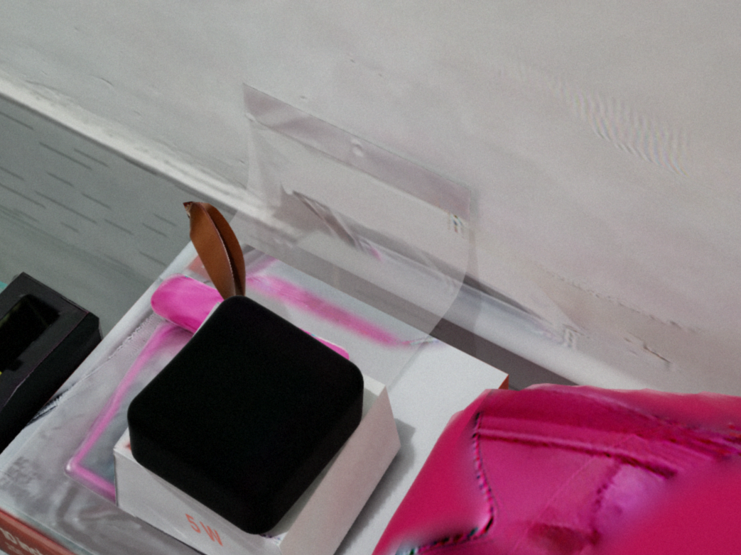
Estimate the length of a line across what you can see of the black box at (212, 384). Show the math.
Actual size ≈ 9.5 cm
Opposite edges: (144, 467), (273, 312)
Size in the image = √((273 − 144)² + (467 − 312)²) = 202 px
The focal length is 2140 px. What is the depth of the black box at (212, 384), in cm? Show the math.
Depth = focal length × actual size ÷ size in the image = 2140 × 9.5 ÷ 202 = 100.6 cm
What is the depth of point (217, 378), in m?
0.99
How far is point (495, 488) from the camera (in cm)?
98.3
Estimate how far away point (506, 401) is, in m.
1.00
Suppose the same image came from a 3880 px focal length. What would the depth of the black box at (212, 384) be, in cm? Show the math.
Depth = focal length × actual size ÷ size in the image = 3880 × 9.5 ÷ 202 = 182.5 cm
